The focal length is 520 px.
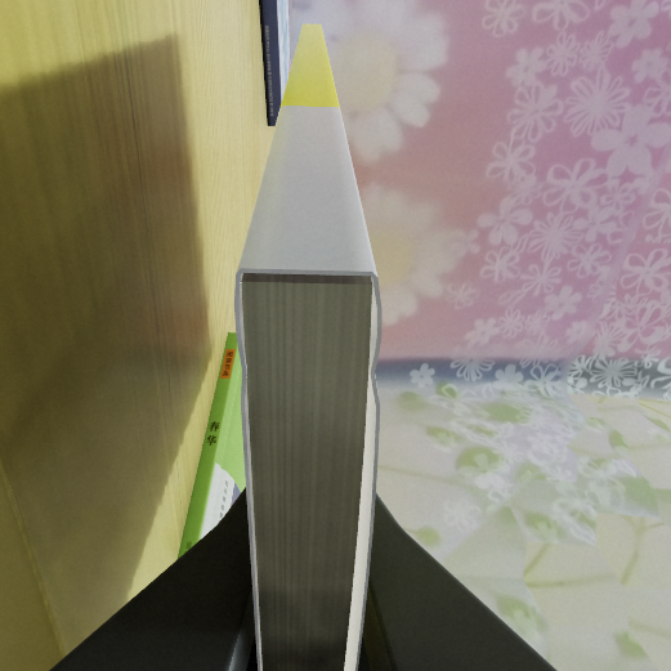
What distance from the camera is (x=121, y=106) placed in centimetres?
16.9

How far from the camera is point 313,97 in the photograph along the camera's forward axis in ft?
0.257

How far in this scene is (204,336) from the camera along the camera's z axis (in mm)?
298

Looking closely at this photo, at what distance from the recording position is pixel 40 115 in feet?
0.402

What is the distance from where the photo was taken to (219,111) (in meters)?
0.313

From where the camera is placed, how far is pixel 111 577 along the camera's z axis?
0.583 ft

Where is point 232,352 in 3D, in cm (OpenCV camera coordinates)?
(-7.2, 1.1, 35.5)

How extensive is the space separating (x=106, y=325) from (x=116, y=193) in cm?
4.3

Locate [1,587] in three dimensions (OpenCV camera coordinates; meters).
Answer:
(-0.088, 0.066, 0.132)

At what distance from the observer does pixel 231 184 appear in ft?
1.175

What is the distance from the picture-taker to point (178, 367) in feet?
0.816

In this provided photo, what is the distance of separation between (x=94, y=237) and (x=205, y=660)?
5.33 inches

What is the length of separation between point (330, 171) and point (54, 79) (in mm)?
118

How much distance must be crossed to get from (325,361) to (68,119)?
13.7 centimetres

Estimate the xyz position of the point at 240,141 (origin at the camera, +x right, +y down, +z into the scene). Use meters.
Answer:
(-0.072, -0.144, 0.385)

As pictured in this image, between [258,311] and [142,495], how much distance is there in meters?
0.199

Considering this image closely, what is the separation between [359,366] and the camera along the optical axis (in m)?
0.035

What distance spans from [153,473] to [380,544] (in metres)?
0.171

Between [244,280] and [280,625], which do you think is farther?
[280,625]
